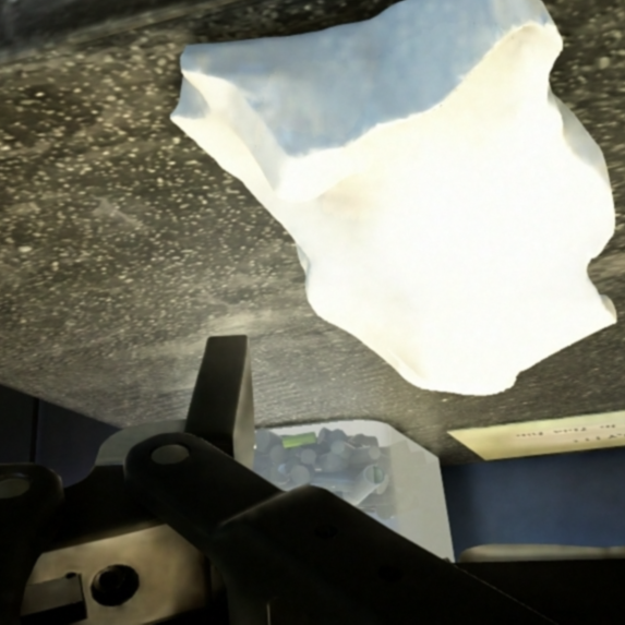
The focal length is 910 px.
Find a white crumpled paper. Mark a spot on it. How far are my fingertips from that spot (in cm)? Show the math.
Where the fingertips would meet: at (478, 349), depth ≈ 17.3 cm
White crumpled paper: at (384, 166), depth ≈ 20.2 cm
Forward = object depth - fingertip depth = 20.2 - 17.3 = 2.9 cm
Right of the fingertips ≈ -1.6 cm
Down from the fingertips ≈ -3.9 cm
Total distance = √(forward² + right² + down²) = √(2.9² + (-1.6)² + (-3.9)²) = 5.1 cm
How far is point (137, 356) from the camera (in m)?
0.460
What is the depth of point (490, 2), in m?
0.192
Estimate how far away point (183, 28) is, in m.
0.217
